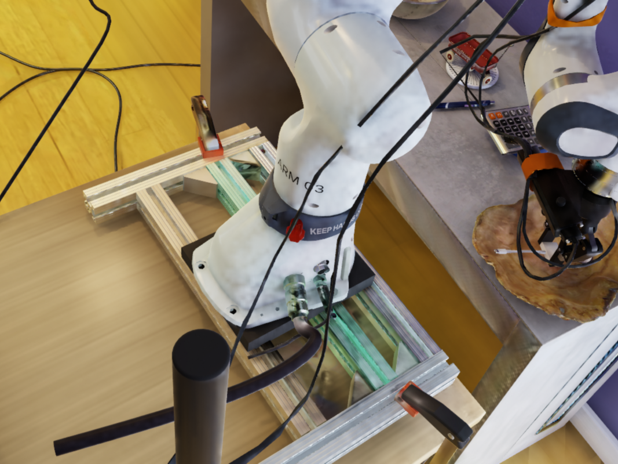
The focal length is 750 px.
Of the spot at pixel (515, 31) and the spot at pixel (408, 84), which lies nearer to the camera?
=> I'd say the spot at pixel (408, 84).
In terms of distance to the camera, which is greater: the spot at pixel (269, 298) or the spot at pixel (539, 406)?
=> It's the spot at pixel (539, 406).
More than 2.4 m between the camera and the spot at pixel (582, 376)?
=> No
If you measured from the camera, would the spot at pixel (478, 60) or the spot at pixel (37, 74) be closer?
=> The spot at pixel (478, 60) is in front.
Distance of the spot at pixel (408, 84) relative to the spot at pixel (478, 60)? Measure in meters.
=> I'd say 0.79 m.
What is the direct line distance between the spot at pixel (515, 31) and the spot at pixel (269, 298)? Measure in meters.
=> 0.92 m or so.
